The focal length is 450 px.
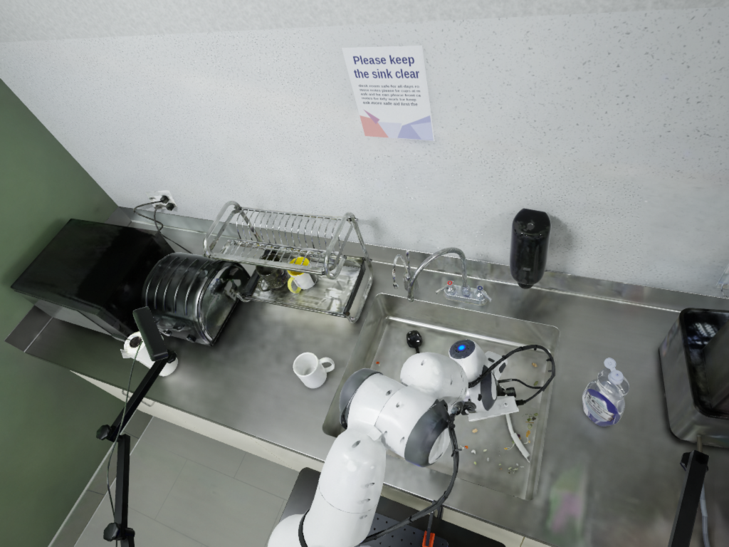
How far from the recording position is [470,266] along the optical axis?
1.571 m

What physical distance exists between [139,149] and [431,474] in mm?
1531

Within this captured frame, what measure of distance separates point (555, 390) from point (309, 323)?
847mm

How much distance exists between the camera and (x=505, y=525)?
3.800 ft

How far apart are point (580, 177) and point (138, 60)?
4.194 feet

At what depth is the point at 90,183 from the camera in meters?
2.038

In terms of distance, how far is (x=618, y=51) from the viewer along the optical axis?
0.860 m

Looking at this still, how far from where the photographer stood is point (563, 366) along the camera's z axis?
136.3 centimetres

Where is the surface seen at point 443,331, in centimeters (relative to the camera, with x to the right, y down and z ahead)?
(29.8, 21.8, 170.2)

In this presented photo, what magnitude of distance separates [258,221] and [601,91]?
1304mm

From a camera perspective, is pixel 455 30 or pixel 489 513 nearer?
pixel 455 30

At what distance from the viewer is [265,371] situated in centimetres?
158.3

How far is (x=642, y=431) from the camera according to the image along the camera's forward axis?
121.4 cm

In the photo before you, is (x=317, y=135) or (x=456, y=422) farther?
(x=456, y=422)

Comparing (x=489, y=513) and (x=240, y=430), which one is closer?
(x=489, y=513)

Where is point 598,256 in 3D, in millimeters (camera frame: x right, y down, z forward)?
(679, -51, 1316)

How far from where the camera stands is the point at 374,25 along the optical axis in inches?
38.99

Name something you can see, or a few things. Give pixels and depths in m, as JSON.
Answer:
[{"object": "tap spout", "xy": [465, 282], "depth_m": 1.510}, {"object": "soap dispenser", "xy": [526, 246], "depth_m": 1.234}, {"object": "dish rack", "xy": [327, 294], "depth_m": 1.645}, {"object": "white mug", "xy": [310, 362], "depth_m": 1.518}]
